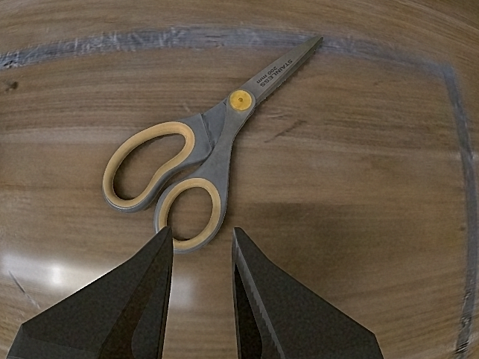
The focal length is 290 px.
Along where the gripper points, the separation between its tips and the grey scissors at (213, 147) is 8.0 centimeters.
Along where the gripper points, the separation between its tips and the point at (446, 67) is 14.2 centimeters.
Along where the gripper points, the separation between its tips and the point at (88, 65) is 13.3 centimeters.
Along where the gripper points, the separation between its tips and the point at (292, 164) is 7.8 centimeters.
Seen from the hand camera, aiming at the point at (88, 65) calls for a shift up.
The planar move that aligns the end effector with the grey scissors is 0.5 centimeters to the right and 0.7 centimeters up.
